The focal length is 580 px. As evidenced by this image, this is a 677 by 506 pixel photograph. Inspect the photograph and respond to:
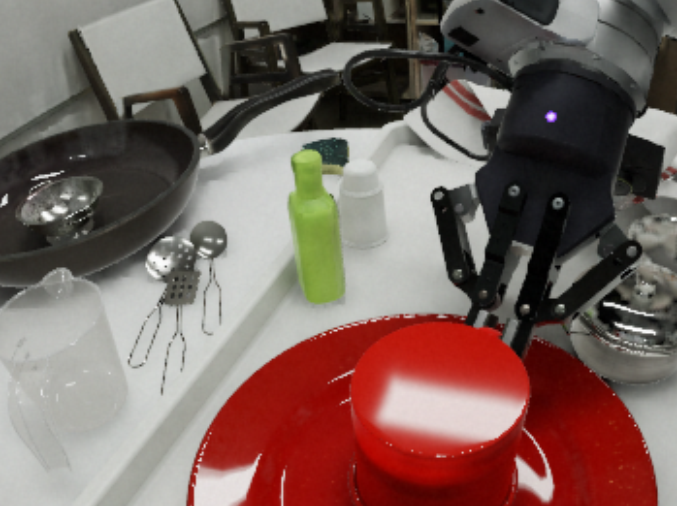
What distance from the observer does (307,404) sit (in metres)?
0.354

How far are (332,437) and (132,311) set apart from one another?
222 millimetres

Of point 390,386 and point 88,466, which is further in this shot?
point 88,466

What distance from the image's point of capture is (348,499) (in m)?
0.305

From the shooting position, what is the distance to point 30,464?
33.9 cm

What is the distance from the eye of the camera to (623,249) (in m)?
0.276

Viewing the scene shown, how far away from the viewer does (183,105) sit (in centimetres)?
135.1

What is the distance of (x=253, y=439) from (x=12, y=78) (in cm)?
142.8

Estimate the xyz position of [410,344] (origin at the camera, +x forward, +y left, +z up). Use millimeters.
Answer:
(272, -34, -43)

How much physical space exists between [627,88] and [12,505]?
0.453m

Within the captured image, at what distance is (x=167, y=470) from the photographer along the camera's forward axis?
1.084 ft

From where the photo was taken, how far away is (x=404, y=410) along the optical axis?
9.46 inches

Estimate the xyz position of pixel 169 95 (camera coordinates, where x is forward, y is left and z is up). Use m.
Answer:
(1.356, 0.416, 0.388)

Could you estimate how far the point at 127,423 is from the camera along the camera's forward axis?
14.53 inches

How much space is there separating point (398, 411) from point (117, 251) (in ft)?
1.149

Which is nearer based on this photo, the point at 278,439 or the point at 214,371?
the point at 278,439
